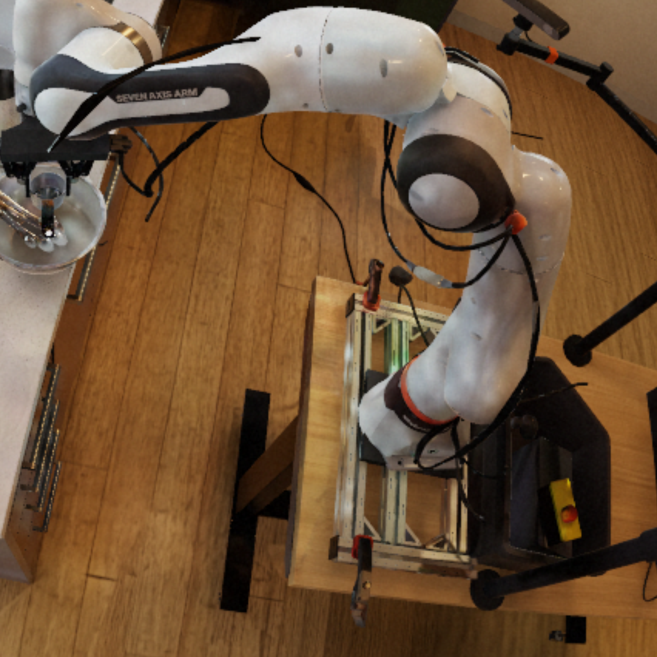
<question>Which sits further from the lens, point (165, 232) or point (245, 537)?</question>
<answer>point (165, 232)</answer>
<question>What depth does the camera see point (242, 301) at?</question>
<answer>2.14 m</answer>
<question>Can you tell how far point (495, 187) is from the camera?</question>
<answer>0.62 m</answer>
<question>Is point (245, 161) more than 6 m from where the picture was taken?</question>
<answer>no</answer>
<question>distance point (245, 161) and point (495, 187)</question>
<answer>1.92 m</answer>
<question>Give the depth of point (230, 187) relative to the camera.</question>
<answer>2.34 m</answer>
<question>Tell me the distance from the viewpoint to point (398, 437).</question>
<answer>1.10 m</answer>
